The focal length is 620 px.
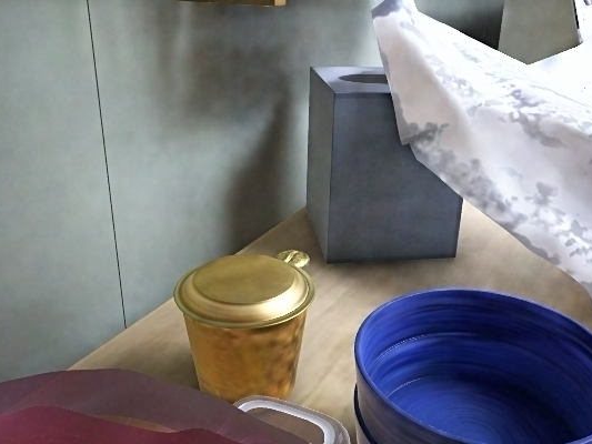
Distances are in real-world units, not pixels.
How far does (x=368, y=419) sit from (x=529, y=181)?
22.3 cm

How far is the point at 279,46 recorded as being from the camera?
0.53 meters

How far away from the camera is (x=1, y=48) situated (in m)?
0.30

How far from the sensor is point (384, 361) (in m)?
0.30

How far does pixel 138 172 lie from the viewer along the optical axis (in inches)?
16.02

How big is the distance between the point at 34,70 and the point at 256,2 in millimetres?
131

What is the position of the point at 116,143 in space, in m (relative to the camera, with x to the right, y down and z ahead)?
(-0.111, -0.048, 0.384)

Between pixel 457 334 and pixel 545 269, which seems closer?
pixel 457 334

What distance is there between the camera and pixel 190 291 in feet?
1.05

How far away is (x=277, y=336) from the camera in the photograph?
0.31 m

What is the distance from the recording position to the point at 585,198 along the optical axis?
40.1 centimetres

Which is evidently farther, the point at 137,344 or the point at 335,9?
the point at 335,9

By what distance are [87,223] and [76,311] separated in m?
0.06

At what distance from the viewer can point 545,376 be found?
29.4 centimetres

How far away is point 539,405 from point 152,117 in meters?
0.28

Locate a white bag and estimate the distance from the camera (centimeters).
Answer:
(537, 169), 40.4 centimeters

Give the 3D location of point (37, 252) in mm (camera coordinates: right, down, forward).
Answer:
(-145, 17, 348)

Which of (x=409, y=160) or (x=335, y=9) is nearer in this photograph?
(x=409, y=160)
